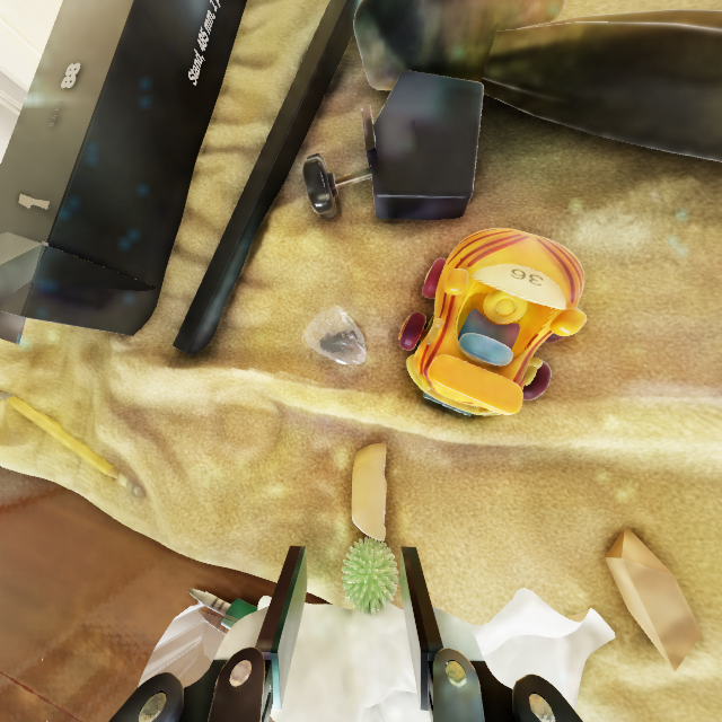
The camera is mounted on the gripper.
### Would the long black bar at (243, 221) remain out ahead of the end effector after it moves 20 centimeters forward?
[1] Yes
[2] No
2

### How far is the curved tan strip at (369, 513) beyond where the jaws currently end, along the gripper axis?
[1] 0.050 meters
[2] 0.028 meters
1

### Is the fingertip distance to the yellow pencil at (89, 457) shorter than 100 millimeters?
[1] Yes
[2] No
2

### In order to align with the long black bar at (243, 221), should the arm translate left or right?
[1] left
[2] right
1

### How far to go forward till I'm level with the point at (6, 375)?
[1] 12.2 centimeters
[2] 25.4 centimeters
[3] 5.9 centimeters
1

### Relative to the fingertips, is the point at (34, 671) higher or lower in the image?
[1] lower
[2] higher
1

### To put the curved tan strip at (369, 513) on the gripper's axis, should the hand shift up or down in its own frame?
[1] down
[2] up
1

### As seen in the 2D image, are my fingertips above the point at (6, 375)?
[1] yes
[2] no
2

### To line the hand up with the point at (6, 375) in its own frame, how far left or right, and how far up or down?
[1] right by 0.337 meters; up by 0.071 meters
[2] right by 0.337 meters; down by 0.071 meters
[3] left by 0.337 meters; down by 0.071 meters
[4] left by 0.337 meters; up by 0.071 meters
4

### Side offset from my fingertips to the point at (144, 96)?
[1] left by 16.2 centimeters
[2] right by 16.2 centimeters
1

